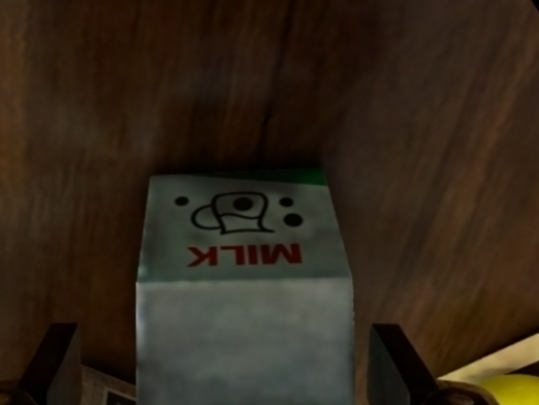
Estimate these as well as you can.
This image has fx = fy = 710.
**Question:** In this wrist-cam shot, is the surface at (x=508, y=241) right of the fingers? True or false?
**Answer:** true

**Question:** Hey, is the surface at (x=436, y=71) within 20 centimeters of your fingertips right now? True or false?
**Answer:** true

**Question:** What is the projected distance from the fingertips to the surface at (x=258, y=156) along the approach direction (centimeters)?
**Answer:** 3.4 centimeters

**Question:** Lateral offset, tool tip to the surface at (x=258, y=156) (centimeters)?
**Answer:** 1.1 centimeters right

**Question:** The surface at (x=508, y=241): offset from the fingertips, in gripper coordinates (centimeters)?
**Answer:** 9.2 centimeters right, 1.6 centimeters up, 4.4 centimeters forward

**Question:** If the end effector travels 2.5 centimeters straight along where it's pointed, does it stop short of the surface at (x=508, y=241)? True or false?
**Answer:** true

